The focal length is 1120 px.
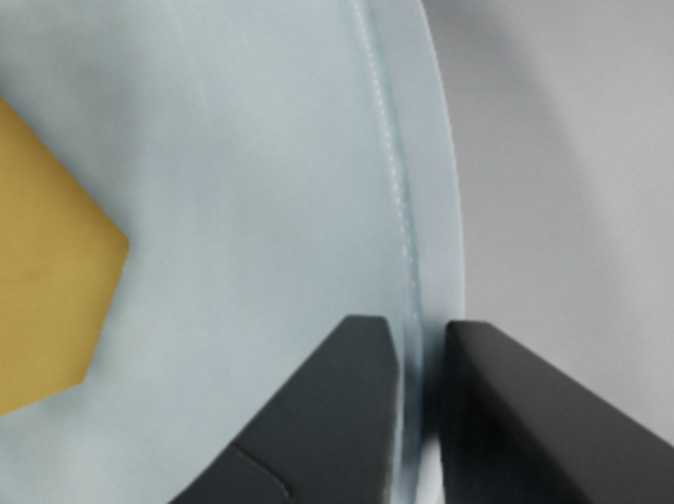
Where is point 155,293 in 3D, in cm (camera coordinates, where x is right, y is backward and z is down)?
(-2.5, -15.7, 0.6)

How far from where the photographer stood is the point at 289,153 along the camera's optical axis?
0.131 meters

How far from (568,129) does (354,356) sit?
0.124 m

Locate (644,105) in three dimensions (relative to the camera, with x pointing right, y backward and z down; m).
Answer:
(0.053, -0.195, -0.025)

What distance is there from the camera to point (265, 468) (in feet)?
0.238

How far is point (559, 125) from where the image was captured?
208 millimetres

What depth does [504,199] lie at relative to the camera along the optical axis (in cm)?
22.2

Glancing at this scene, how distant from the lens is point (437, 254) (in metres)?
0.103

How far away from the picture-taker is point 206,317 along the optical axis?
15.0 centimetres

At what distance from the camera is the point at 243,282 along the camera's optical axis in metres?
0.143

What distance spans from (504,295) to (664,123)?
0.052 metres

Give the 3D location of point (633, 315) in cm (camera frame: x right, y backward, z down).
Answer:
(5.4, -20.9, 1.1)

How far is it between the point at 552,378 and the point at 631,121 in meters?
0.116

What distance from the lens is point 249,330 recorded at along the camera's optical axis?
0.145 m

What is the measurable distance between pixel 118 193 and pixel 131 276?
0.48 inches

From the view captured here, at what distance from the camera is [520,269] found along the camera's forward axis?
224 millimetres
